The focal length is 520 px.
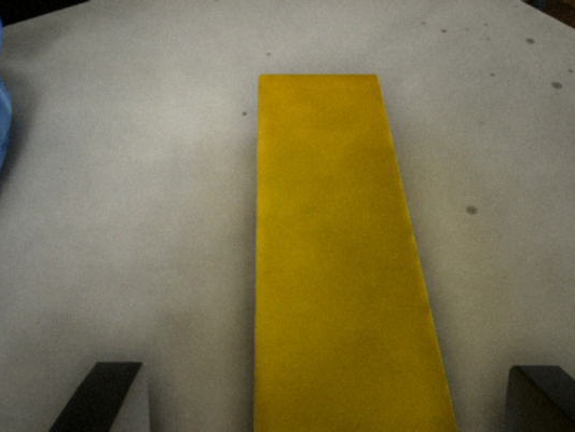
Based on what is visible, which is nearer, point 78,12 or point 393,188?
point 393,188

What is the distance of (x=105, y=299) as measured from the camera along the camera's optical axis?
0.334 feet

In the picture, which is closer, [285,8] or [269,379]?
[269,379]

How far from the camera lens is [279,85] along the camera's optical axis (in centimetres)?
11.6

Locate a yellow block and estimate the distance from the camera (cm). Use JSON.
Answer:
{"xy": [348, 363], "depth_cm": 7.6}

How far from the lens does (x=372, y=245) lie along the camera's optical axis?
0.089 metres

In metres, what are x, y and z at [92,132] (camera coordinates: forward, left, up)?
(0.132, 0.051, 0.022)

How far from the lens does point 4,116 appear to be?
12.2 centimetres

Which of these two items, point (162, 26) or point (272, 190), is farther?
point (162, 26)

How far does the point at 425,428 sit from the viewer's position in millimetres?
70

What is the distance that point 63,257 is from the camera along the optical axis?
0.354 feet

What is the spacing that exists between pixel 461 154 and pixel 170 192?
72 mm

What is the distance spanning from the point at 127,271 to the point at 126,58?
0.251ft

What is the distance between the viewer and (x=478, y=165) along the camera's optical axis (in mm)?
129

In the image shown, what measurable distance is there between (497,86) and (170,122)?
0.092m

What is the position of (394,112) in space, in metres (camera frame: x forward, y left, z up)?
(0.141, -0.029, 0.028)

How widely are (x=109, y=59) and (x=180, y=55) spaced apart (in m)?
0.021

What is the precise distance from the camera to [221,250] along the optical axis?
111 mm
